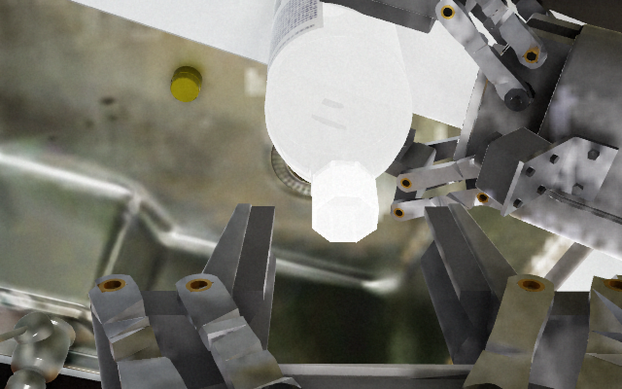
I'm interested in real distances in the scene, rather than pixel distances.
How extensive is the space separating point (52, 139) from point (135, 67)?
136 mm

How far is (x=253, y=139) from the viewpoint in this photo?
71.1 cm

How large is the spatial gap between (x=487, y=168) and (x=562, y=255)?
1.167ft

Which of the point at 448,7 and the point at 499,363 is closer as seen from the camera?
the point at 499,363

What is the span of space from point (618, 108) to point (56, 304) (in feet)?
1.777

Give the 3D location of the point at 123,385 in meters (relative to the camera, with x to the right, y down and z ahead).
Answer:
(-0.033, 0.034, 0.114)

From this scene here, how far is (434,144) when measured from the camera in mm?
336

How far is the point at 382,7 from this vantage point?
283 mm

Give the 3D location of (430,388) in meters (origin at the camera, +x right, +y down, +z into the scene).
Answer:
(0.022, 0.036, 0.120)

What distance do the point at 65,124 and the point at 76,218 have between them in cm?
10.1

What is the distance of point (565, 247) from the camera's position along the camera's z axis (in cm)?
56.9

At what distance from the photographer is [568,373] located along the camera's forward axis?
149mm

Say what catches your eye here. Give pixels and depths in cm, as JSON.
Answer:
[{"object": "metal tap", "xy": [43, 352], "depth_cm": 59.4}, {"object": "translucent white bottle", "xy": [340, 129], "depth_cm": 24.6}]

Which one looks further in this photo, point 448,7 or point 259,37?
point 259,37

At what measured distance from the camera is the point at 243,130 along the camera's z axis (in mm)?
703

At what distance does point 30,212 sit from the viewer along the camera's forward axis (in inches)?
26.83

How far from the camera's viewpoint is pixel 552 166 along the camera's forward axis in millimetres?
262

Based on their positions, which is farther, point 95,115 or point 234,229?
point 95,115
